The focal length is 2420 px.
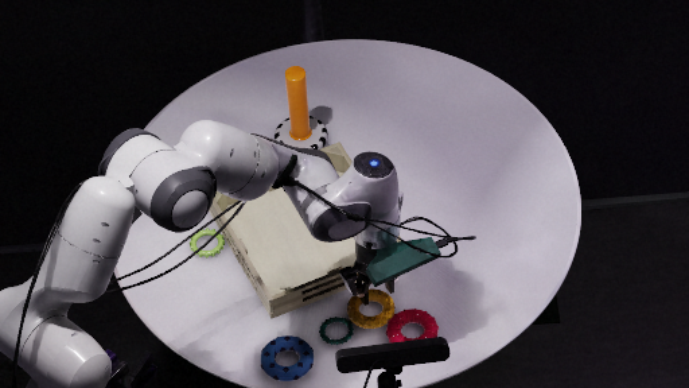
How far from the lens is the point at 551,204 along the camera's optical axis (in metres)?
4.599

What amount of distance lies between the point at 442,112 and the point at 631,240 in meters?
1.271

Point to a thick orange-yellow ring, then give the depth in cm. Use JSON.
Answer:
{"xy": [378, 318], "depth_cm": 440.9}

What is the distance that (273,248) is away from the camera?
4556 millimetres

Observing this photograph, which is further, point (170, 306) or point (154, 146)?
point (170, 306)

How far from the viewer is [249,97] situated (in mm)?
4825

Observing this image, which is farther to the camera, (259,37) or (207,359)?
(259,37)

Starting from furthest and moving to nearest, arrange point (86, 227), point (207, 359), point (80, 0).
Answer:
1. point (80, 0)
2. point (207, 359)
3. point (86, 227)

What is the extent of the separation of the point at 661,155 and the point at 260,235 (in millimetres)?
1597

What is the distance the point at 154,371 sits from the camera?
447.8 centimetres

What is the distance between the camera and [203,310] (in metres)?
4.469

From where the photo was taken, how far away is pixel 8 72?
5538 millimetres

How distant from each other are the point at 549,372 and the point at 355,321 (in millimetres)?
1333

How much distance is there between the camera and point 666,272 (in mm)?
5830

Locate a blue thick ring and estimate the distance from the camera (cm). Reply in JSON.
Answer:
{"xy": [280, 375], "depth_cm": 433.2}

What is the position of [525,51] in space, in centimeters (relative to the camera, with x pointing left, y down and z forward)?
(-41.8, -32.8, 558.0)

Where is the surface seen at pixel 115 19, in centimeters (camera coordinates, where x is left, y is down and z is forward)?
(51.6, -39.2, 543.2)

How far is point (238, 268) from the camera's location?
4.532 m

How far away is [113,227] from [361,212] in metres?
0.505
